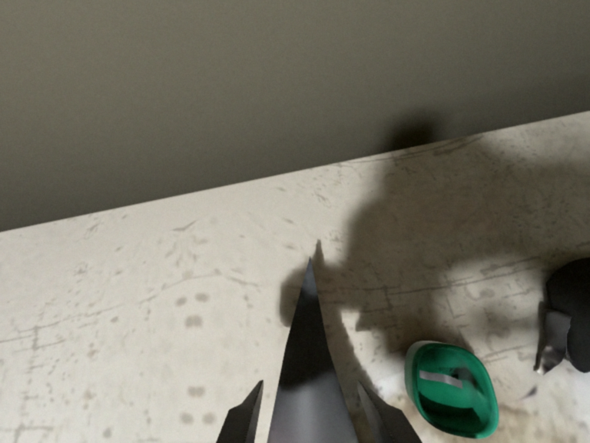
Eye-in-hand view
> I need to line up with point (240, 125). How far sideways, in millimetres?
left: 103 mm
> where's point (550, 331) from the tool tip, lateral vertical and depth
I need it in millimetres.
right: 217 mm; up: 21 mm; forward: 32 mm
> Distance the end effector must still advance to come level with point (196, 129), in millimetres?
144 mm
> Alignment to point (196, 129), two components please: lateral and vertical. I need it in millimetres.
left: 173 mm; up: 284 mm
